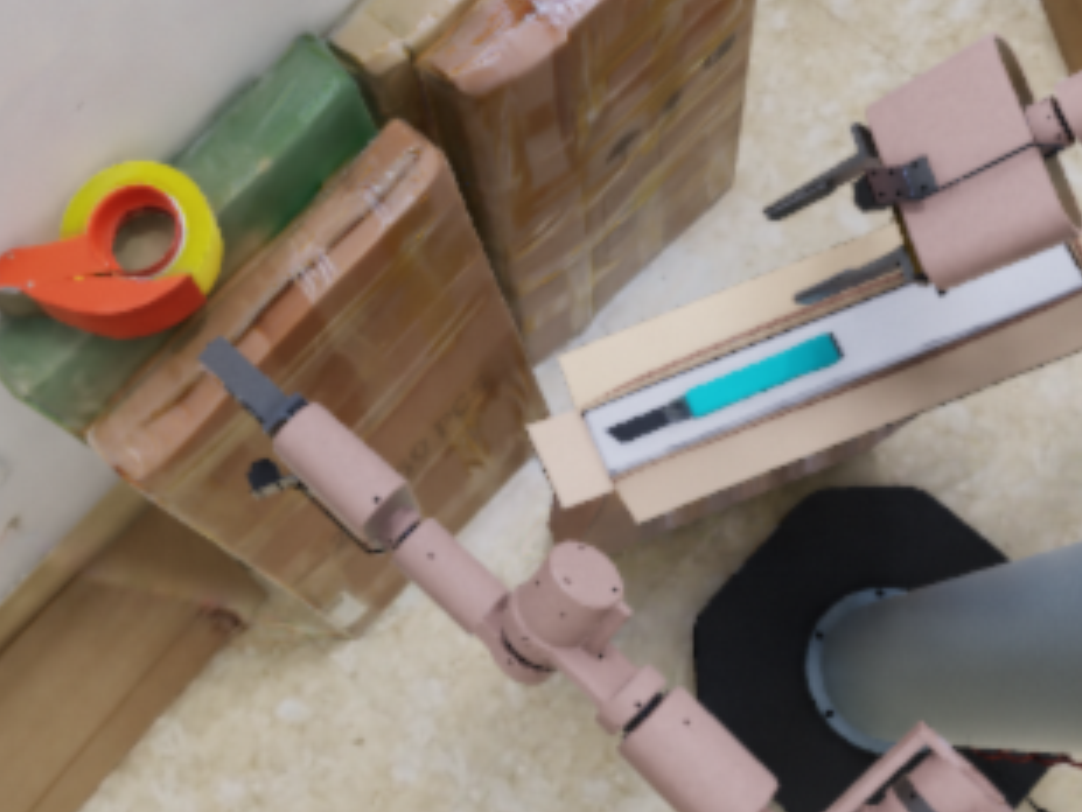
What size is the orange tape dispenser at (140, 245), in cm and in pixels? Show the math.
True size ≈ 15.9 cm
Opposite edges: (58, 318), (202, 192)
Size in the image = √((202 − 58)² + (318 − 192)²) = 191 px
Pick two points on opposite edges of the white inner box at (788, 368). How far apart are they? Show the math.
True size ≈ 44.1 cm
Opposite edges: (595, 445), (1071, 258)
Size in the image = √((1071 − 595)² + (445 − 258)²) = 511 px
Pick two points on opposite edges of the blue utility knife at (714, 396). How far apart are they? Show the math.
True size ≈ 20.4 cm
Opposite edges: (616, 437), (840, 344)
Size in the image = √((840 − 616)² + (437 − 344)²) = 243 px
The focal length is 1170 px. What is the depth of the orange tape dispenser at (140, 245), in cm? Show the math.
Depth = focal length × true size / size in the image = 1170 × 15.9 / 191 = 97.4 cm
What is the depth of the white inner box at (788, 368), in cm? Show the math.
Depth = focal length × true size / size in the image = 1170 × 44.1 / 511 = 101.0 cm
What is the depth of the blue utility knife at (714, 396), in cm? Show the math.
Depth = focal length × true size / size in the image = 1170 × 20.4 / 243 = 98.2 cm
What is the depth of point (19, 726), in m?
1.574
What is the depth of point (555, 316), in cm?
157.7
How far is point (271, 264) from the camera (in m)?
1.055
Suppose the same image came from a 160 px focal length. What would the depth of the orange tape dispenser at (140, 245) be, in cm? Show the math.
Depth = focal length × true size / size in the image = 160 × 15.9 / 191 = 13.3 cm
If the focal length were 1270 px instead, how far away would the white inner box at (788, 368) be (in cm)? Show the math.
Depth = focal length × true size / size in the image = 1270 × 44.1 / 511 = 109.6 cm
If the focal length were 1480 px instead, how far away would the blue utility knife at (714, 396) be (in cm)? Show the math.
Depth = focal length × true size / size in the image = 1480 × 20.4 / 243 = 124.2 cm
